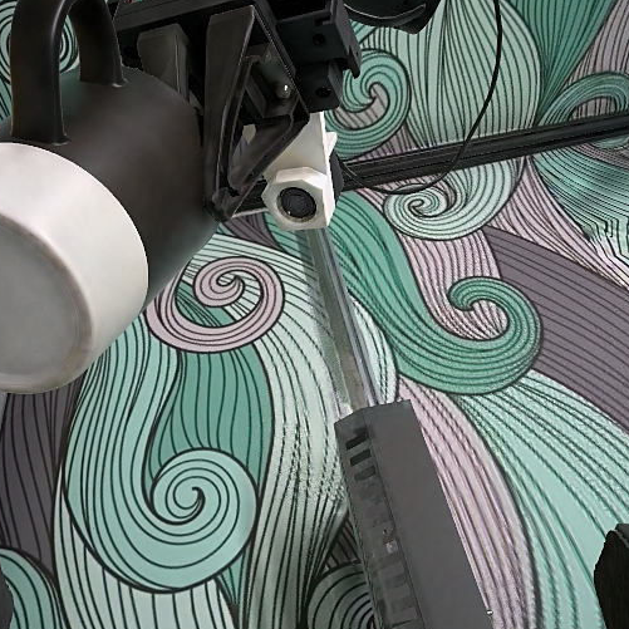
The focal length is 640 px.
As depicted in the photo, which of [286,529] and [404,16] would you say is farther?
[286,529]

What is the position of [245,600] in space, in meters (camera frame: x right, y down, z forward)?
(-0.060, 0.248, 0.565)

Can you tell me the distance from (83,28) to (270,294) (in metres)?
0.601

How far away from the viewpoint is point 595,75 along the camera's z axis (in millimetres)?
906

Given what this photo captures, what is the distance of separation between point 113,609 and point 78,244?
494 mm

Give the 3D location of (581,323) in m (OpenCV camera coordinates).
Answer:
(0.301, 0.009, 0.727)

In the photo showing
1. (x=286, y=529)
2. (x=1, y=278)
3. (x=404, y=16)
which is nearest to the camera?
(x=1, y=278)

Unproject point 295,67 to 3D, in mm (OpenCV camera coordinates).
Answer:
(-8, -110, 279)

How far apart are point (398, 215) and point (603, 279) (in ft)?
0.898

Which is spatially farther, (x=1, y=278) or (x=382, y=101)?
(x=382, y=101)

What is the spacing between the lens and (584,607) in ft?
1.743

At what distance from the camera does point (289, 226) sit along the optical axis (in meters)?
0.347

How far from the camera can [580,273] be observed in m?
0.779

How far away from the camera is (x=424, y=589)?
15.74 inches

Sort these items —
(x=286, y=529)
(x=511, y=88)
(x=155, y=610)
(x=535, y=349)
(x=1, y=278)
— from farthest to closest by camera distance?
(x=511, y=88) → (x=535, y=349) → (x=286, y=529) → (x=155, y=610) → (x=1, y=278)

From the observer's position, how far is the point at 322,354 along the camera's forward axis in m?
0.736

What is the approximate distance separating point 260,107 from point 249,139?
0.204 feet

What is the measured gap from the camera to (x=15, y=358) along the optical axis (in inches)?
7.64

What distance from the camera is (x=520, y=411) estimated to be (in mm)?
660

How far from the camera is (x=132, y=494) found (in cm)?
64.0

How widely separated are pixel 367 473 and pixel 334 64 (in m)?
0.384

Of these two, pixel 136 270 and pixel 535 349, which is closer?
pixel 136 270

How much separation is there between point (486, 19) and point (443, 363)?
1.492 ft
